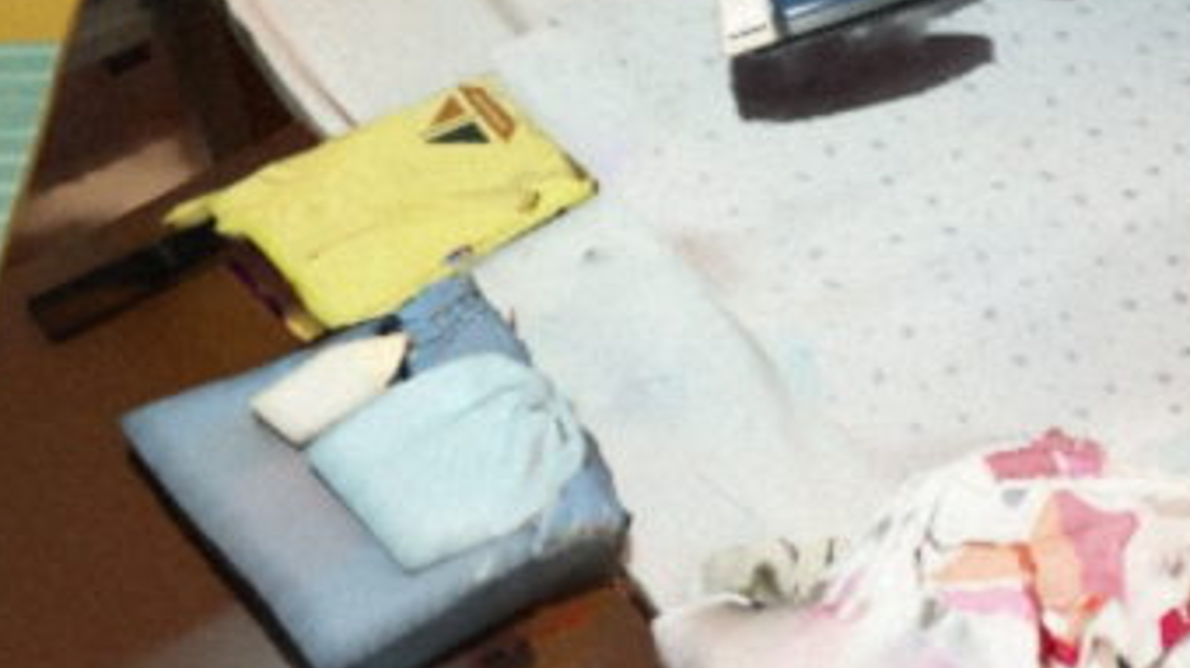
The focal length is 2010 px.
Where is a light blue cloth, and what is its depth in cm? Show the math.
Location: (425, 445)
Edge pixels: (363, 524), (556, 386)
Apparent size = √((556 − 363)² + (524 − 386)²) = 237 px
True size ≈ 14.0 cm
Depth = focal length × true size / apparent size = 2010 × 14.0 / 237 = 118.7 cm
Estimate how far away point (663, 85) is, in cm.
147.2
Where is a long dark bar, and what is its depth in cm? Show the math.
Location: (89, 295)
Edge pixels: (35, 325), (237, 234)
Apparent size = √((237 − 35)² + (325 − 234)²) = 222 px
True size ≈ 14.2 cm
Depth = focal length × true size / apparent size = 2010 × 14.2 / 222 = 128.6 cm
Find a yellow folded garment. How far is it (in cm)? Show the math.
Location: (453, 173)
Edge pixels: (277, 267), (535, 122)
Apparent size = √((535 − 277)² + (267 − 122)²) = 296 px
True size ≈ 20.8 cm
Depth = focal length × true size / apparent size = 2010 × 20.8 / 296 = 141.2 cm
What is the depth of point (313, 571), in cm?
114.0
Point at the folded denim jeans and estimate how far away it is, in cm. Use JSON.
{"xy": [355, 631], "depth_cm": 111.4}
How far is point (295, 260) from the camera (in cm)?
134.5
